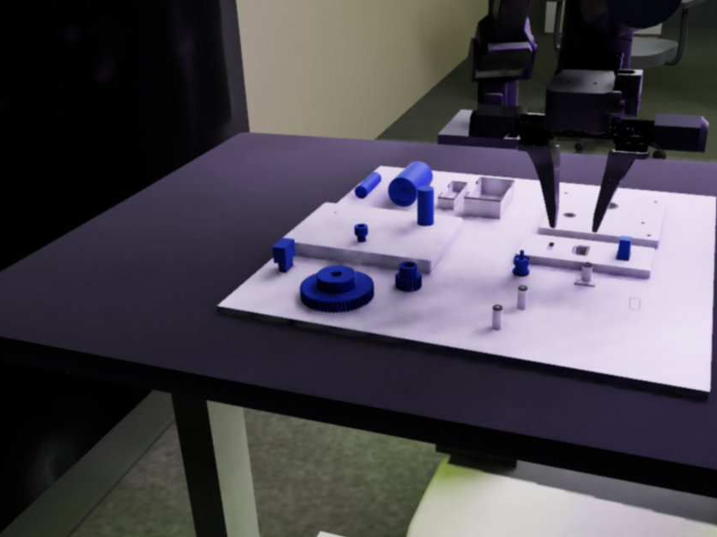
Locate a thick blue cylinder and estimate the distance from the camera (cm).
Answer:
[410, 176], 84.1 cm

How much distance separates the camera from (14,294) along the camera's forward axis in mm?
705

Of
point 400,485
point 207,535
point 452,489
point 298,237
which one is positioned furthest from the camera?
point 400,485

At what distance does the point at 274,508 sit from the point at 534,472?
619mm

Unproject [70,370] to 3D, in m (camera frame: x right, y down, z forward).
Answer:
(-0.232, 0.082, 0.630)

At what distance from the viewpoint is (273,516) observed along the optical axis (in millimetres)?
1648

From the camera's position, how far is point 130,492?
5.681 feet

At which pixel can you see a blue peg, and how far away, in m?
(426, 198), 0.751 m

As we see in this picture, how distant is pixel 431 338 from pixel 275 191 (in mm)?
390

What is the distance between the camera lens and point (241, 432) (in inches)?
41.28

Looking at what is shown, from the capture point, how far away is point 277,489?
1723 mm

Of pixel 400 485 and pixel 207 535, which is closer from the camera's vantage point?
pixel 207 535

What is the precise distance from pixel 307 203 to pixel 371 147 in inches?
8.54

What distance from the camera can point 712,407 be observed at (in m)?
0.518

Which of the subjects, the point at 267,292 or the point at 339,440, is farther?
the point at 339,440

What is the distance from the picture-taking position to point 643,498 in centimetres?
124.4

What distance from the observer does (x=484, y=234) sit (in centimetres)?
77.3

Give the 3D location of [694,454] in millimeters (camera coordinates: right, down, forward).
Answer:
(204, 113, 476)

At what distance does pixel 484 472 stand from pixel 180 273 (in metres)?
0.772
